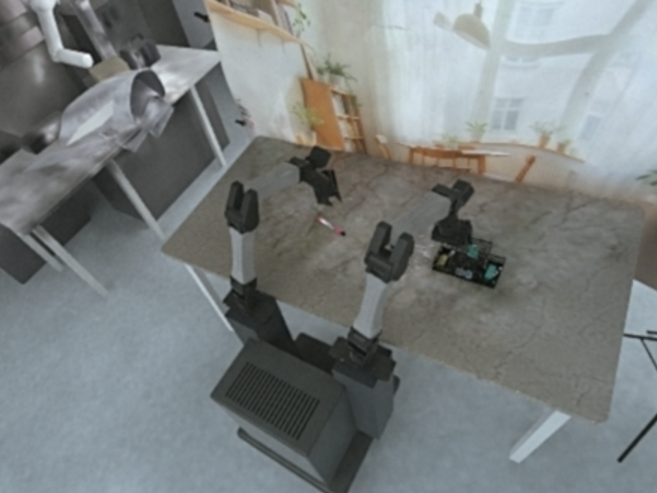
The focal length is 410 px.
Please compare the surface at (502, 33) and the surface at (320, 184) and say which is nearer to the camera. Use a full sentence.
Out of the surface at (502, 33) and the surface at (320, 184), closest to the camera is the surface at (502, 33).

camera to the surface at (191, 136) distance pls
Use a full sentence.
In camera coordinates, the surface at (191, 136) has a depth of 9.7 ft.

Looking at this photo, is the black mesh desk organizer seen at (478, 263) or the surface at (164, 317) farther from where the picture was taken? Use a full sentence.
Between the black mesh desk organizer seen at (478, 263) and the surface at (164, 317), the more distant from the lens is the surface at (164, 317).

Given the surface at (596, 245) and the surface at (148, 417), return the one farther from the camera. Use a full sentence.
Of the surface at (596, 245) and the surface at (148, 417), the more remote from the camera is the surface at (148, 417).

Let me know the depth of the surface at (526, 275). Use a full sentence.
The camera sees the surface at (526, 275) at a depth of 4.5 ft.

